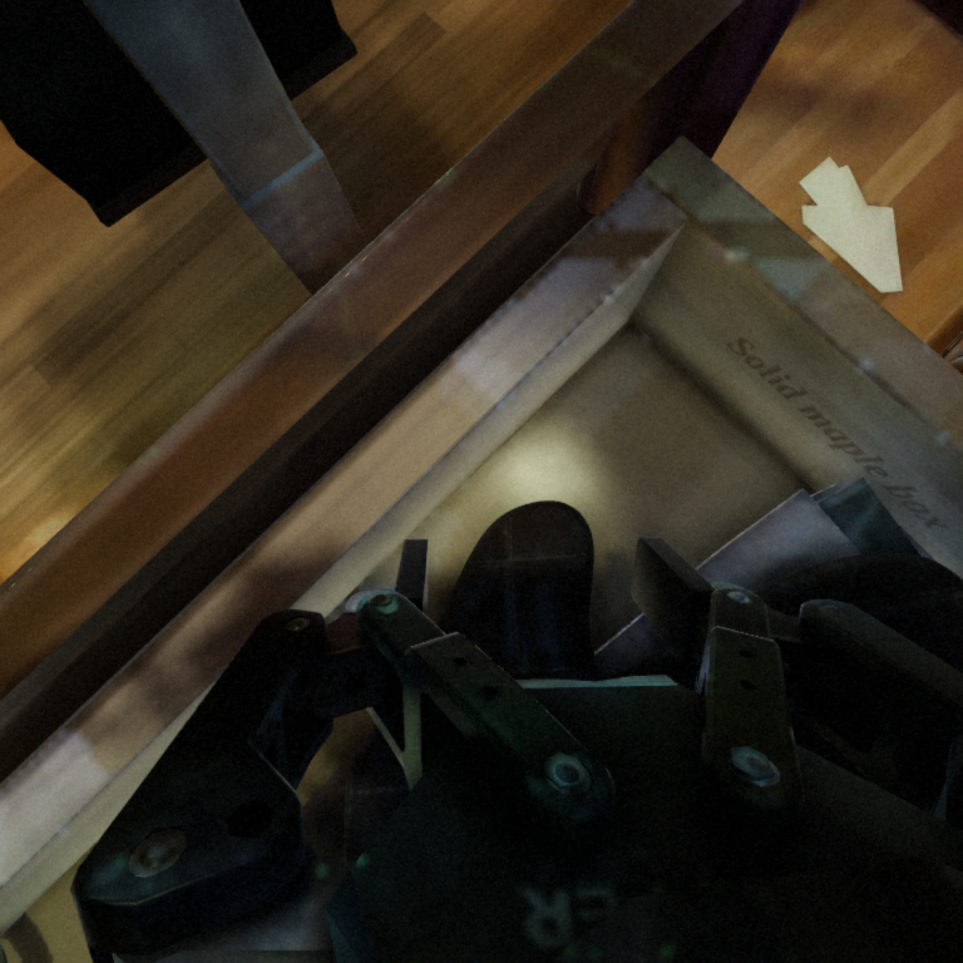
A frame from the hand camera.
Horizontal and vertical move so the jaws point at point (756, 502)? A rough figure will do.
right by 0.09 m, up by 0.01 m
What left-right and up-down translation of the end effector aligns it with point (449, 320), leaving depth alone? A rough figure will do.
left by 0.02 m, up by 0.08 m
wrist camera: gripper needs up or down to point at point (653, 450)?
up
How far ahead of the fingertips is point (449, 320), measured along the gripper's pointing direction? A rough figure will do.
0.02 m
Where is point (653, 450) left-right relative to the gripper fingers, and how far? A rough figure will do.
right by 0.06 m
